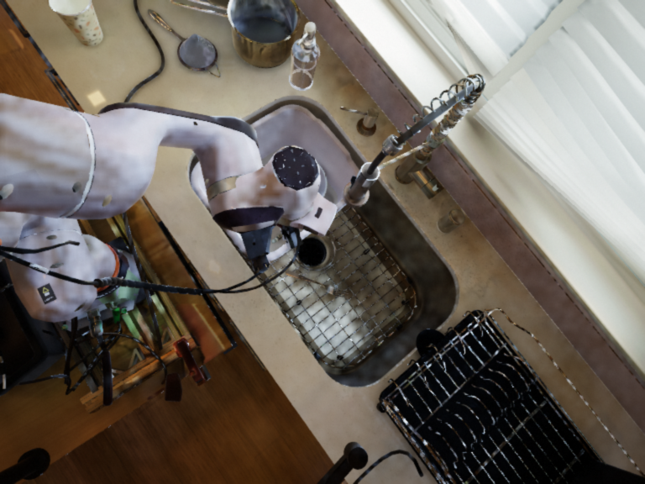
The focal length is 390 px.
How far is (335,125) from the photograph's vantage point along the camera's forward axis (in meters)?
1.04

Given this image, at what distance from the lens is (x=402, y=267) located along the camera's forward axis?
47.31 inches

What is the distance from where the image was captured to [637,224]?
723 mm

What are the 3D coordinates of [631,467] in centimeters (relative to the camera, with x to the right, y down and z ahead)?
(72.8, 53.2, 92.6)

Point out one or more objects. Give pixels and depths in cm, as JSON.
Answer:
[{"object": "faucet", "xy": [359, 196], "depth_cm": 75.9}, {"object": "sink grid rack", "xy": [402, 302], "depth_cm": 118.8}, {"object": "paper cup", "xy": [81, 9], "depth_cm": 93.9}, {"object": "dish rack", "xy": [514, 422], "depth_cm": 88.1}, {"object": "metal pot", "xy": [267, 47], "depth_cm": 94.5}, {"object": "cone strainer", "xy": [199, 57], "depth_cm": 97.2}]

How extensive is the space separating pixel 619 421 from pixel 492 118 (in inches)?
31.07

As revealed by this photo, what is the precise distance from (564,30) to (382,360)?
31.45 inches

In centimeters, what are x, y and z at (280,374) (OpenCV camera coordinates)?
(-9.1, 28.8, 85.6)

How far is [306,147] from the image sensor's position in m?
1.15

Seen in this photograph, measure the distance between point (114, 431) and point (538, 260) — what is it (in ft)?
5.43

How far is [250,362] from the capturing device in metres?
1.72

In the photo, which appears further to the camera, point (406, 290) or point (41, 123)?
point (406, 290)

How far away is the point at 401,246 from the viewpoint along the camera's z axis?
1.14 meters

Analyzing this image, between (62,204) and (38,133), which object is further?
(62,204)

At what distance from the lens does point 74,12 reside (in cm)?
93.7

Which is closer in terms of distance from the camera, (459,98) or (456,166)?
(459,98)

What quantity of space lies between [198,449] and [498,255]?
139.1 cm

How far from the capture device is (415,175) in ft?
3.11
